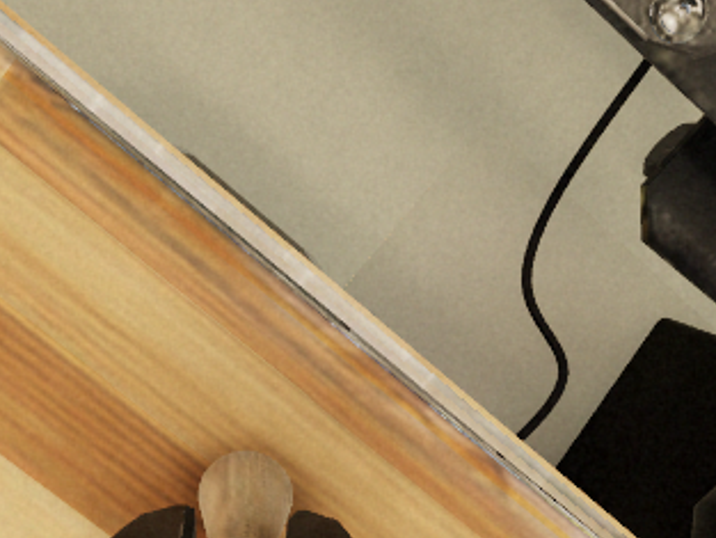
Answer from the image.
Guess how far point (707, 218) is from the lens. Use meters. 0.242 m
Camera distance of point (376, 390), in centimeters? 21.8 cm
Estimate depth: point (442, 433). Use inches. 8.7 in
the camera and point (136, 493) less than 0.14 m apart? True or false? false
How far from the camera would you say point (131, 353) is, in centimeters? 21.1 cm
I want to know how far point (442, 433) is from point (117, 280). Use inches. 3.5 in
